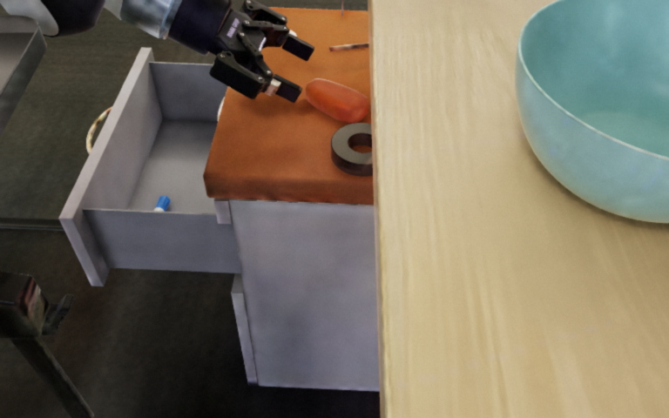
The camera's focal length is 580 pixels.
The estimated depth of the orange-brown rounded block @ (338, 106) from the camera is 72.4 cm.
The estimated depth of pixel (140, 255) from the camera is 82.0 cm.
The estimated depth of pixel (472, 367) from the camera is 26.7 cm.
